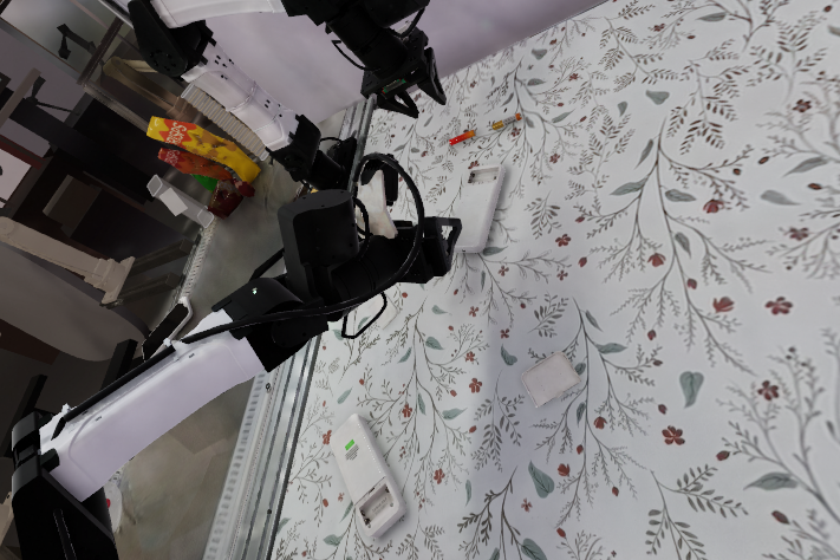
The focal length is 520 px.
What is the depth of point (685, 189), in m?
0.545
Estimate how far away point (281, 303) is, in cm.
47.3
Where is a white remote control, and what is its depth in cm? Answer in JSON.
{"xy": [362, 451], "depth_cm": 62.9}
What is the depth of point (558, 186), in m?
0.654
